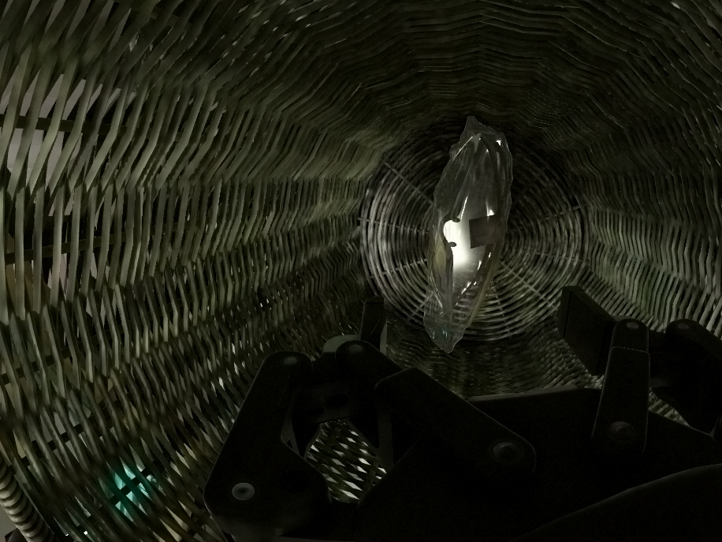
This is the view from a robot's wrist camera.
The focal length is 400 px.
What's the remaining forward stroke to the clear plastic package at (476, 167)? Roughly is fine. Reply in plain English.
Approx. 9 centimeters.
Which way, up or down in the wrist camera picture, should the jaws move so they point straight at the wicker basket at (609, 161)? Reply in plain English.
I'd say up.
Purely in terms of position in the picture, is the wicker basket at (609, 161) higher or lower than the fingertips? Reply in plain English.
The wicker basket at (609, 161) is higher in the picture.
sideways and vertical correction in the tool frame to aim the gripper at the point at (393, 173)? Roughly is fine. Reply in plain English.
Go 3 centimeters to the left and 4 centimeters up.
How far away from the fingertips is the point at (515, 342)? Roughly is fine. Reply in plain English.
Something like 16 centimeters.
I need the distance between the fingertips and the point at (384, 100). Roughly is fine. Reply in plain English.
I estimate 11 centimeters.
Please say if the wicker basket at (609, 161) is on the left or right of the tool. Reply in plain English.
It's right for the wicker basket at (609, 161).
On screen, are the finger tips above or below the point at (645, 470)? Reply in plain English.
The finger tips appear above the point at (645, 470) in the camera image.
